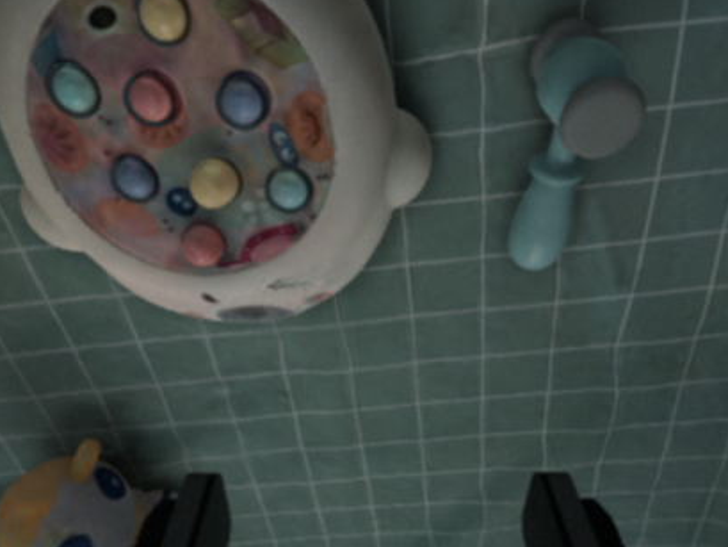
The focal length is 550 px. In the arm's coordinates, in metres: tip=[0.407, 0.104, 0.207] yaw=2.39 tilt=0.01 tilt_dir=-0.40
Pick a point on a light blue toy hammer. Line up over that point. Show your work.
Light blue toy hammer: pixel (588, 70)
Spot straight below the gripper: (371, 196)
Offset right in the image ≈ 0.091 m
Offset up in the image ≈ 0.062 m
Image right, in the arm's axes = (cos(yaw), sin(yaw)) = (cos(2.39), sin(2.39)) = (-0.731, 0.683)
Image up, in the arm's axes = (-sin(yaw), cos(yaw)) = (-0.683, -0.731)
Move = offset right × image right + offset up × image up = 0.091 × (-0.731, 0.683) + 0.062 × (-0.683, -0.731) = (-0.109, 0.017) m
Goal = tip + move = (0.407, 0.104) + (-0.109, 0.017) = (0.298, 0.121) m
Length of the move = √((-0.109)² + 0.017²) = 0.110 m
Lined up already (within 0.02 m)? 0.110 ≥ 0.02, so no
